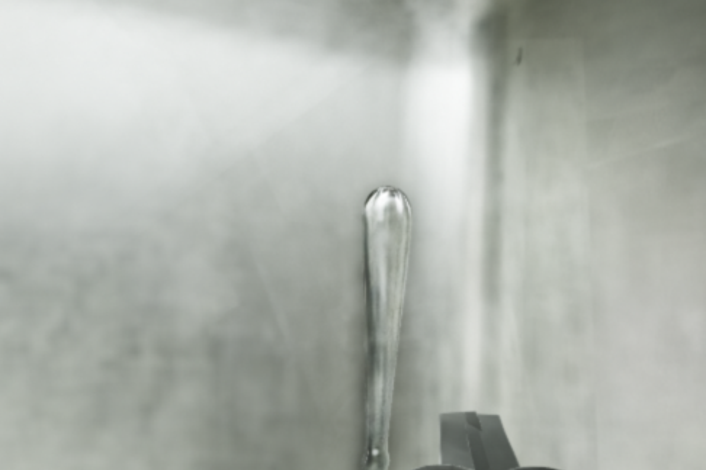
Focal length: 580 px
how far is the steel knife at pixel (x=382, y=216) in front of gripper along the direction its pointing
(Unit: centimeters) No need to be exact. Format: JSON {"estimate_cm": 12}
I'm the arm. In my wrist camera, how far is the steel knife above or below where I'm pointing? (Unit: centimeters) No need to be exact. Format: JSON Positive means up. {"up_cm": 6}
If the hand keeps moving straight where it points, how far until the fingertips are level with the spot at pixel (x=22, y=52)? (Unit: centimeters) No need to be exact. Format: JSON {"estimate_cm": 6}
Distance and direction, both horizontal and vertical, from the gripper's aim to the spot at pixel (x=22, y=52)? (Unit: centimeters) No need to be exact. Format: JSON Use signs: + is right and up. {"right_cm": -14, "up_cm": 11}
